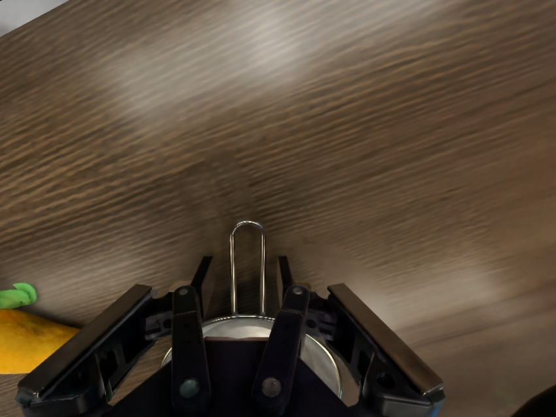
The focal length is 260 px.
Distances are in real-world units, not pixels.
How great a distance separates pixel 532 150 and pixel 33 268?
0.35 metres

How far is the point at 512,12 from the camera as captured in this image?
0.502ft

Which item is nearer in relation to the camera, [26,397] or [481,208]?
[26,397]

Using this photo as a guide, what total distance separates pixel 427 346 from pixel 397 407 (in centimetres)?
16.5

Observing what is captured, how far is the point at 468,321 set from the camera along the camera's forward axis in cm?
21.5

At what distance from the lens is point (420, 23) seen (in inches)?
5.97

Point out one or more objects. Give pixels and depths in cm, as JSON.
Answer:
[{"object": "silver pan", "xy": [236, 320], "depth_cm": 20.3}]

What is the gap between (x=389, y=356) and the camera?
0.321 feet

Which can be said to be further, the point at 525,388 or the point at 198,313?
the point at 525,388

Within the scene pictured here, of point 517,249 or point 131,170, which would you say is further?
point 517,249

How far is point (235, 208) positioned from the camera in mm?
179

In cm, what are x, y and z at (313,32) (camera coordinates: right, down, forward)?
(2.0, -9.9, 15.0)

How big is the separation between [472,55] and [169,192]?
200mm

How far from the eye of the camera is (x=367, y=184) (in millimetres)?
178

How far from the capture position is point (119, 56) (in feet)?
0.48

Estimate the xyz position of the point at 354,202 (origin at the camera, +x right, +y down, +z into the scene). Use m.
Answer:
(0.051, -0.004, 0.181)

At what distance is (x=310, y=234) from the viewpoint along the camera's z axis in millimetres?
187

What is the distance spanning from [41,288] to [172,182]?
0.14 meters
